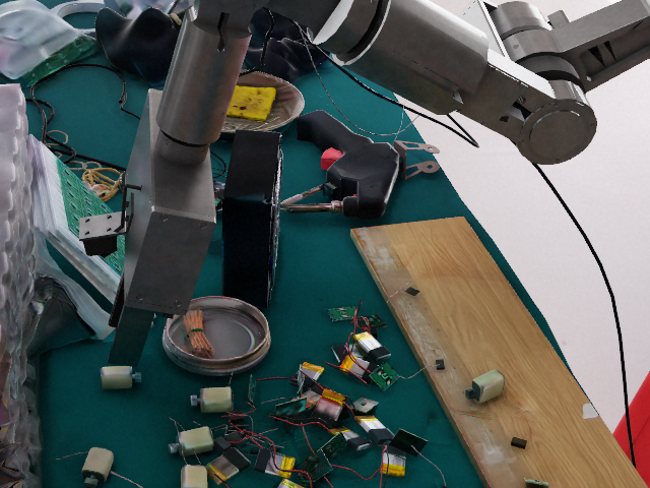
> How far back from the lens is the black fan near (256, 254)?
104.5 cm
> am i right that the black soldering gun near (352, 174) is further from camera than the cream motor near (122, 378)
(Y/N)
Y
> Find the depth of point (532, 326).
107.1 cm
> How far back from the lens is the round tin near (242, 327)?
105.2 cm
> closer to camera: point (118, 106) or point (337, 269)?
point (337, 269)
